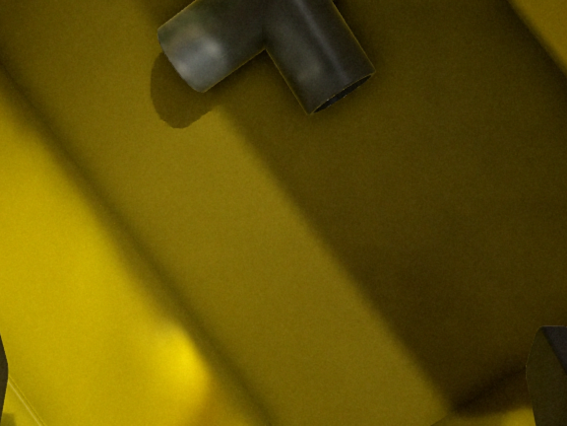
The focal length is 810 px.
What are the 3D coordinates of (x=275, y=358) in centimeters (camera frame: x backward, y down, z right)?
(-23.9, 4.3, -0.2)

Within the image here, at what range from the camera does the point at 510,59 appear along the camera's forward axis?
21.3cm

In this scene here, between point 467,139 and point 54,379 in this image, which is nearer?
point 54,379

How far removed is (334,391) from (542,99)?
99 millimetres

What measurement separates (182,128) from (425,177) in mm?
71

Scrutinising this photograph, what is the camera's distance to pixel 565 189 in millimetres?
215

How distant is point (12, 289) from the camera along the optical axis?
7.02 inches

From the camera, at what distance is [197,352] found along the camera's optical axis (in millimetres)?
232

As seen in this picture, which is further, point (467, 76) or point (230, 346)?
point (230, 346)

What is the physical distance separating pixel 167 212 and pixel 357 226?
0.186 feet

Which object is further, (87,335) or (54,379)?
(87,335)

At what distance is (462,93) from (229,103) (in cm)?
6.4

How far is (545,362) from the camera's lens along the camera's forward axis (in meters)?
0.117

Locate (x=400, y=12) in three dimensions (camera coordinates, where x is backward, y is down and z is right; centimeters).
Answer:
(-21.8, -5.3, 3.1)

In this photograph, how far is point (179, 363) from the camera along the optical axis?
21.9 cm

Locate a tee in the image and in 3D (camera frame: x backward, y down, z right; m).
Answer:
(316, 46), at (-0.204, -0.042, 0.008)

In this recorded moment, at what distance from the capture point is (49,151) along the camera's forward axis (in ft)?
0.771

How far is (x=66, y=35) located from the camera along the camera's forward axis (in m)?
0.240
